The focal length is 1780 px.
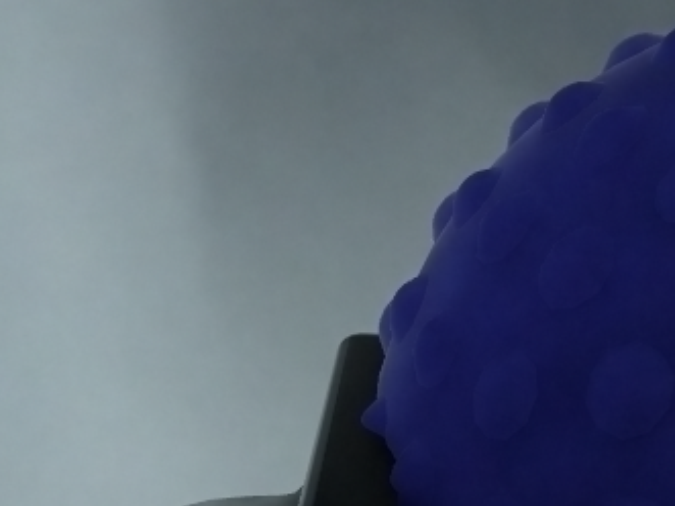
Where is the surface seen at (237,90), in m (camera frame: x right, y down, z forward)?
(-0.015, -0.024, 0.266)

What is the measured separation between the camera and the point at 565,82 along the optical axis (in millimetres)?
259

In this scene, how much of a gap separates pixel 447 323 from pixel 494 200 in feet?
0.037

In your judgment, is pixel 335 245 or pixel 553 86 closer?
pixel 553 86

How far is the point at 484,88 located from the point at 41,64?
0.212ft

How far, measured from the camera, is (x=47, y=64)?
266 mm

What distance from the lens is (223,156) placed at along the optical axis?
0.274 metres

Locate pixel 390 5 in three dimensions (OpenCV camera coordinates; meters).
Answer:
(0.008, -0.035, 0.254)

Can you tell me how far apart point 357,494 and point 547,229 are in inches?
0.93

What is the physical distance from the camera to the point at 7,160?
0.912 ft

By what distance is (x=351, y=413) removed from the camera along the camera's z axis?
0.465 feet

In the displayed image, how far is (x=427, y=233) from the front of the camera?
279 millimetres

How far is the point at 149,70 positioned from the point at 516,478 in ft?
0.511

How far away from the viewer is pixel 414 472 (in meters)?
0.129

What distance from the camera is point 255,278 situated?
28.9cm

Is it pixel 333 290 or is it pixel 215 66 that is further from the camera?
pixel 333 290

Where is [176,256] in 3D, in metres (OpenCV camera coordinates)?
(-0.025, 0.001, 0.287)

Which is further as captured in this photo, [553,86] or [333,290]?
[333,290]

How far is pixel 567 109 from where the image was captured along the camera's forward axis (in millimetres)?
137

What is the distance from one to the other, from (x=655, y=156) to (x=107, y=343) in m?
0.188

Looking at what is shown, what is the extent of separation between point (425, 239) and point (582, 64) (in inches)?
1.60
